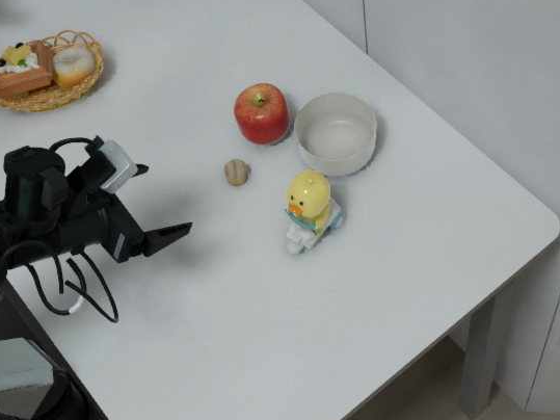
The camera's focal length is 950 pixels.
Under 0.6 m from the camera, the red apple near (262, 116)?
No
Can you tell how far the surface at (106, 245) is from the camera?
That's 1.06 m.
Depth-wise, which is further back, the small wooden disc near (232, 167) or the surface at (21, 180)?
Looks like the small wooden disc near (232, 167).
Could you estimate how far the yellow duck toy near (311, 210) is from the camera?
1.16 m from the camera.
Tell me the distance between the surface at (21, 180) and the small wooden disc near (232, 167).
Straight line: 0.41 m.
